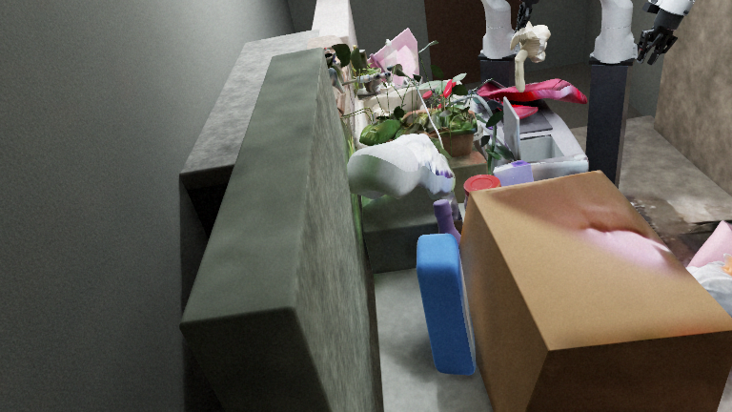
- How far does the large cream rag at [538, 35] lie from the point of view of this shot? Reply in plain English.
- By my estimate, the large cream rag at [538, 35] is 1.86 m from the camera.
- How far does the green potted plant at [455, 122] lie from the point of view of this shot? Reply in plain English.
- By my estimate, the green potted plant at [455, 122] is 1.88 m from the camera.
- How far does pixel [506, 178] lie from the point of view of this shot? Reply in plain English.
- By my estimate, pixel [506, 178] is 1.79 m from the camera.
